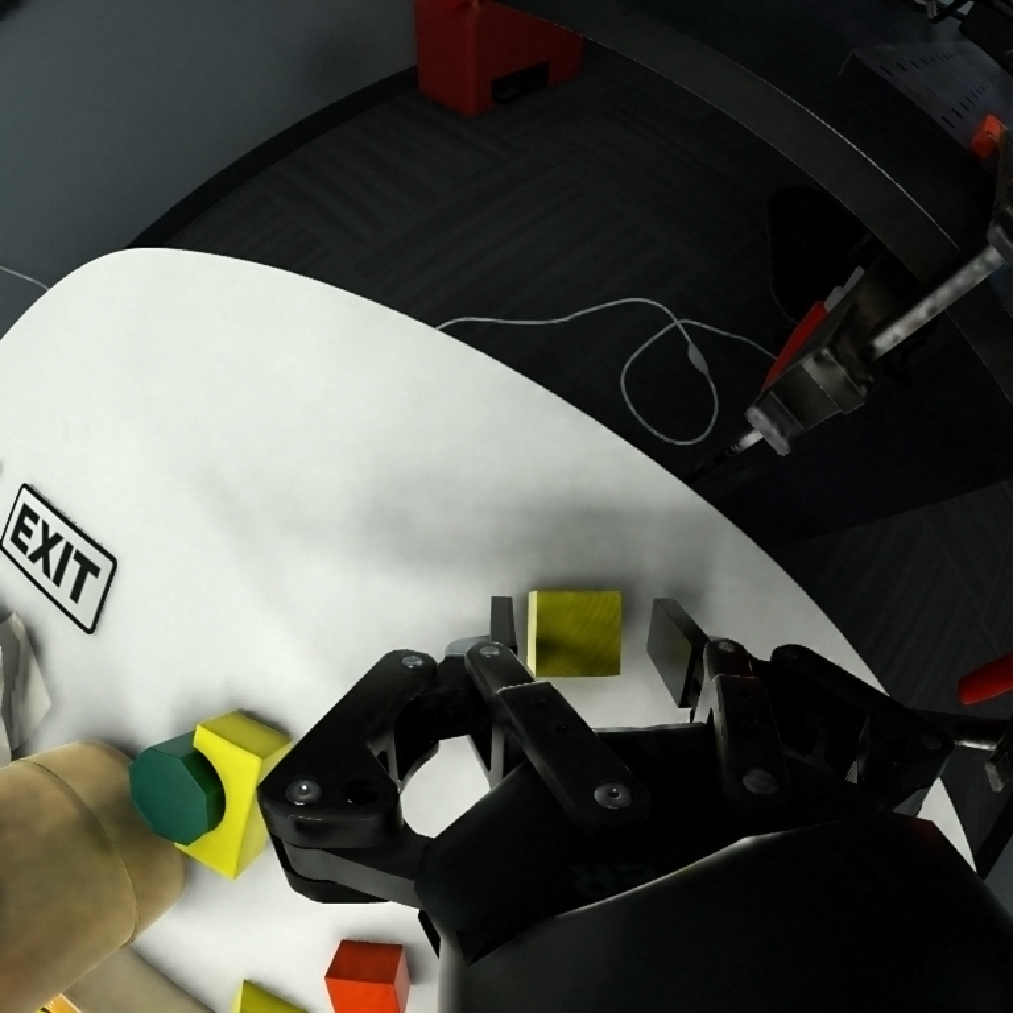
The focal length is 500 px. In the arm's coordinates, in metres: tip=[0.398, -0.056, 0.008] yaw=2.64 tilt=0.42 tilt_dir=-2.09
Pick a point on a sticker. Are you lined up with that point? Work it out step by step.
Sticker: at (30, 536)
Going straight down, the gripper lands at: (569, 619)
Error right in the picture ≈ -0.284 m
Error up in the picture ≈ 0.017 m
Picture right, in the arm's axes = (cos(yaw), sin(yaw)) = (cos(2.64), sin(2.64)) = (-0.877, 0.481)
Picture up, in the arm's axes = (-sin(yaw), cos(yaw)) = (-0.481, -0.877)
Move = error right * picture right + error up * picture up = -0.284 * (-0.877, 0.481) + 0.017 * (-0.481, -0.877) = (0.241, -0.152) m
Target = tip + move = (0.398, -0.056) + (0.241, -0.152) = (0.639, -0.208) m
Distance to move = sqrt(0.241^2 + (-0.152)^2) = 0.285 m
Lined up (within 0.02 m)? 0.285 >= 0.02, so no
